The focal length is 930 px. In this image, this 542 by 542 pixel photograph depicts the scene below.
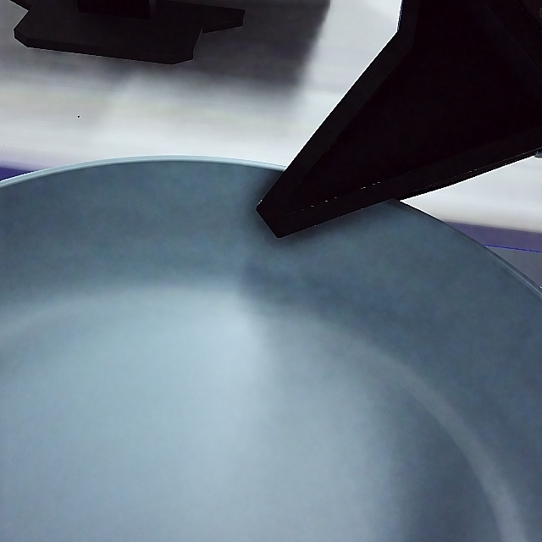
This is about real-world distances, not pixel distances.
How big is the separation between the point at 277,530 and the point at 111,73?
360 mm

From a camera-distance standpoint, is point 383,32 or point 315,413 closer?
point 315,413

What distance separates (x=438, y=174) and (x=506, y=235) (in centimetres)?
21.5

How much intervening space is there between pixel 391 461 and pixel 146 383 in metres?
0.06

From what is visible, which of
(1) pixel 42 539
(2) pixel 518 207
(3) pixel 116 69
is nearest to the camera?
(1) pixel 42 539

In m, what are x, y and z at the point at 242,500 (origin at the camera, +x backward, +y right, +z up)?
(-0.204, -0.006, -0.050)

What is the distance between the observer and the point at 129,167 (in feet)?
0.79

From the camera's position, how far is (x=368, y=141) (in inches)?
9.31

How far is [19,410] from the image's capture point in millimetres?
214

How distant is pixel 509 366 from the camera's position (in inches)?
8.99

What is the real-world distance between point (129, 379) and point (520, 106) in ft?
0.38

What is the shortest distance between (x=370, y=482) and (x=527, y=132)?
0.09m

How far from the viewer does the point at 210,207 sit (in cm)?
25.0

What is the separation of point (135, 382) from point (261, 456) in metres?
0.04

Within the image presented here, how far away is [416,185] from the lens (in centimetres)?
22.9

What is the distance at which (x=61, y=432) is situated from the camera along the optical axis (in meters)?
0.21

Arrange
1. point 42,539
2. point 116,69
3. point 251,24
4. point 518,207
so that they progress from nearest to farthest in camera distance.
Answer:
1. point 42,539
2. point 518,207
3. point 116,69
4. point 251,24

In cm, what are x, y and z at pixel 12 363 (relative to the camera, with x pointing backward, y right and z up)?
(-22.3, -6.2, -2.2)

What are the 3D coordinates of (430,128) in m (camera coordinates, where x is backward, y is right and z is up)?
(-0.233, 0.040, 0.036)

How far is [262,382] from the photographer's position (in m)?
0.23

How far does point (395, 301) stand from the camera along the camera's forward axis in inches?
9.59

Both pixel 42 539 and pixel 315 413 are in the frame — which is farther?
pixel 315 413
